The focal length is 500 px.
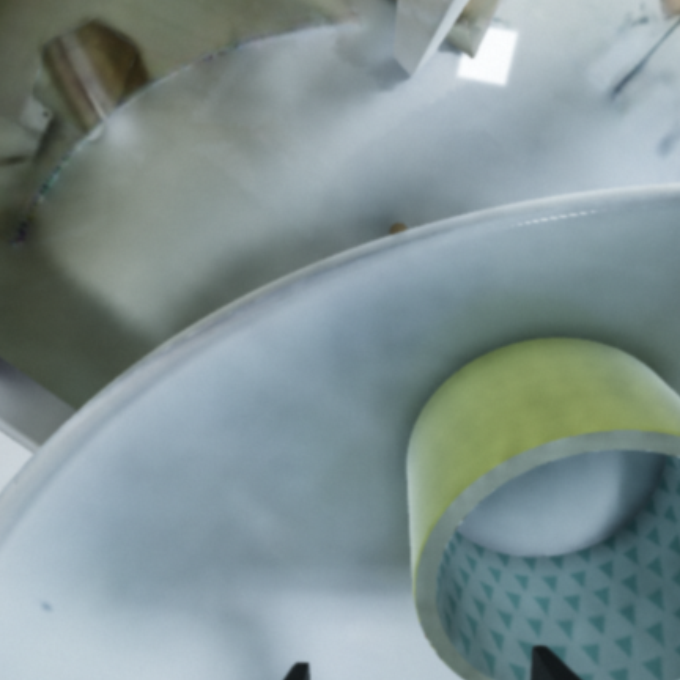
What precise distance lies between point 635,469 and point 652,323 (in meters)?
0.051

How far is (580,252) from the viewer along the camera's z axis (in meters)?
0.130

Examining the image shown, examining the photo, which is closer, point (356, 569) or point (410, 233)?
point (410, 233)

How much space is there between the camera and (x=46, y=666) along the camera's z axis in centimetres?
21.9

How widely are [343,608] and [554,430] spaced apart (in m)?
0.125

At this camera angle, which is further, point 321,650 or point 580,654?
point 321,650

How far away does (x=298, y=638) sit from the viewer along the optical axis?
0.663 ft

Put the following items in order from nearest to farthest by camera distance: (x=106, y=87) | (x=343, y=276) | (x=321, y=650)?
(x=343, y=276), (x=321, y=650), (x=106, y=87)

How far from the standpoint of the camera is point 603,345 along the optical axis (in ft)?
0.454

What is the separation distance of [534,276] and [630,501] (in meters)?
0.087

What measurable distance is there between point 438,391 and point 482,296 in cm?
3.2

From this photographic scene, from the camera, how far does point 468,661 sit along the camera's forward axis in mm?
133

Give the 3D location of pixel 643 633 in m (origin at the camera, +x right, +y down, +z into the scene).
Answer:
(0.085, 0.080, 0.143)

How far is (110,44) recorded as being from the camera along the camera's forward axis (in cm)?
63.6

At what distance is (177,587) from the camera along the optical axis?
19.6 centimetres

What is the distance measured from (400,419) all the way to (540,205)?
0.077m

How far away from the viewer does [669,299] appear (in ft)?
0.437

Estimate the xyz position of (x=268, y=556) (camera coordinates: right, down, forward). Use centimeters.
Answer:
(-2.4, 7.3, 18.6)

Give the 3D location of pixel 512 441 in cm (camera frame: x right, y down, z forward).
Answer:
(3.8, 2.1, 10.9)

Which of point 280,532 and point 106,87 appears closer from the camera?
point 280,532

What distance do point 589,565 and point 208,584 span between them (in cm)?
13.1

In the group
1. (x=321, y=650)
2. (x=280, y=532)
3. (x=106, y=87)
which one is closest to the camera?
(x=280, y=532)

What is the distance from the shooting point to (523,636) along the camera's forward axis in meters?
0.150
